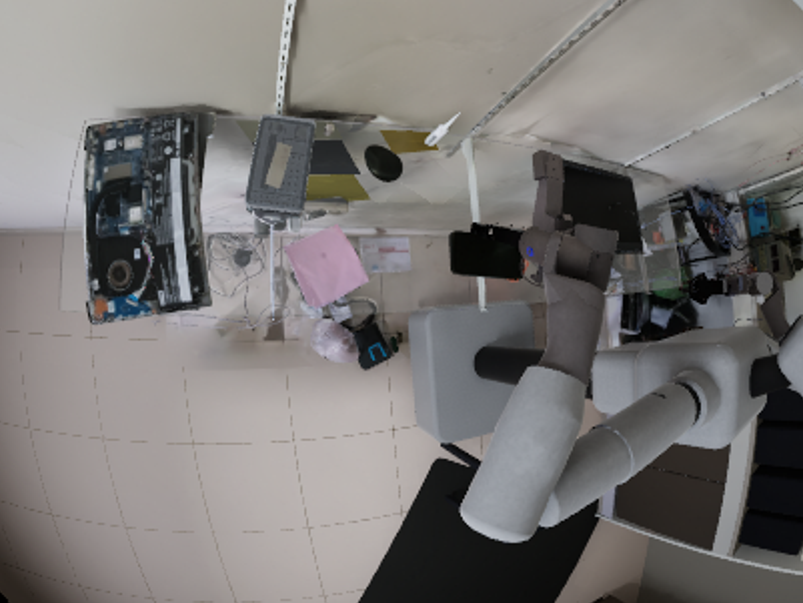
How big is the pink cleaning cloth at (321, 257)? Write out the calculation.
Real span ≈ 11.1 cm
Edges: (311, 234), (340, 297)
Span in the image = √((340 - 311)² + (297 - 234)²) = 69 px
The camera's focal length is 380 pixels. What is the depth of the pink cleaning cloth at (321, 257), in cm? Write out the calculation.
Depth = focal length × real span / span in the image = 380 × 11.1 / 69 = 61.1 cm
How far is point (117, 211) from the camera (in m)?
0.450
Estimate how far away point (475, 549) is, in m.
1.428
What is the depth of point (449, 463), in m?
1.477
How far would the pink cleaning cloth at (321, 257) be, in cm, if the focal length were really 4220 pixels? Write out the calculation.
Depth = focal length × real span / span in the image = 4220 × 11.1 / 69 = 678.9 cm
